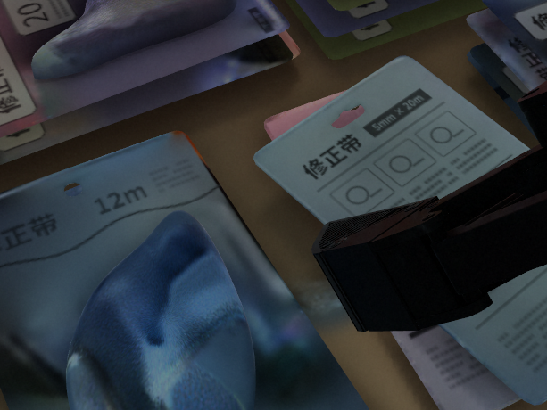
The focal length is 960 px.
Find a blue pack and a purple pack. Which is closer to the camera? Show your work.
Blue pack: at (54, 282), depth ≈ 34.1 cm
Purple pack: at (11, 77), depth ≈ 40.1 cm
Comparison: 34.1 < 40.1
Closer to the camera: blue pack
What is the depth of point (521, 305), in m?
0.34
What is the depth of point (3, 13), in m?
0.42
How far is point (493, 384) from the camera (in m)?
0.34
